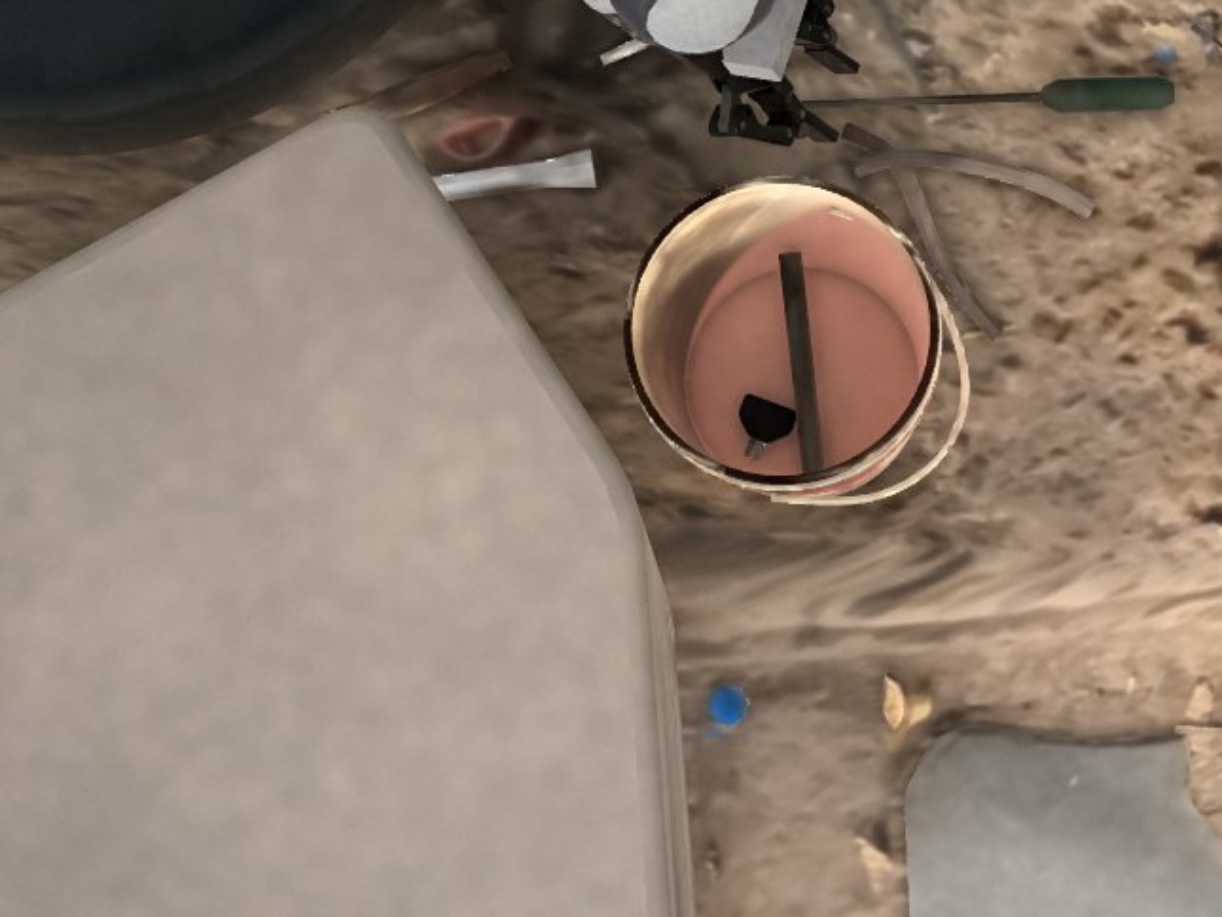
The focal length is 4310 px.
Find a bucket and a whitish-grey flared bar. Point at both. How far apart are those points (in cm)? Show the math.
Bucket: at (700, 349), depth ≈ 304.5 cm
Whitish-grey flared bar: at (489, 184), depth ≈ 305.4 cm
Gap in the image plane ≈ 19.0 cm
Depth gap = 305.4 − 304.5 = 0.9 cm
Straight-line distance = √(gap in the image plane² + depth gap²) = √(19.0² + 0.9²) = 19.0 cm
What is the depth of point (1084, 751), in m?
3.124
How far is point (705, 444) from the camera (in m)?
3.031
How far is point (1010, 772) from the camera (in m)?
3.120
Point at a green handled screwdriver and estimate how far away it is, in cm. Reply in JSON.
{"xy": [1150, 89], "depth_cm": 306.9}
